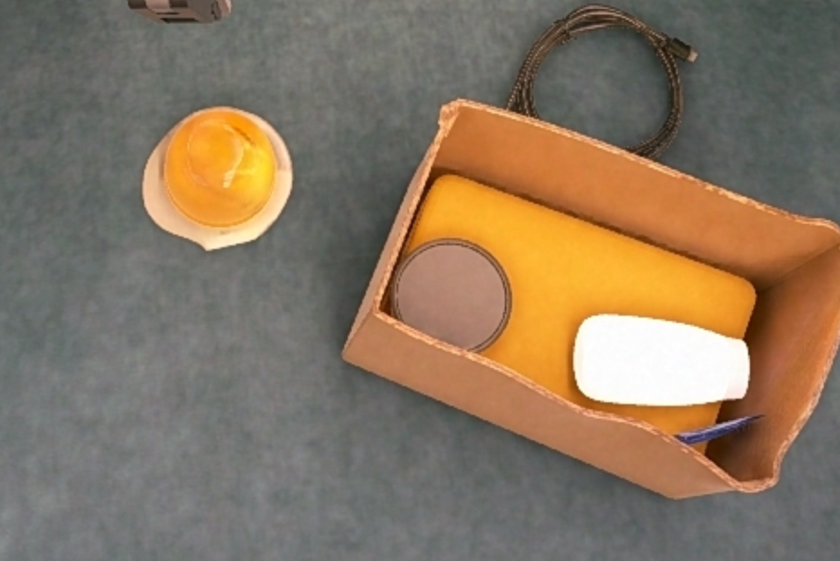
Query: how wide would u say the orange dome at <215, 183> is
Give it in centimeters. Leave out the unit.
Result: 9.3
Query: Depth to the orange dome at <215, 183>, please. Give it in centimeters. Leave out the unit.
Result: 85.4
Query: From the orange dome at <215, 183>, how far is the cable at <658, 44> in centimeters? Leave out the unit.
Result: 32.2
Query: Depth estimate for the cable at <658, 44>, please. Give it in centimeters. Leave out the unit.
Result: 93.8
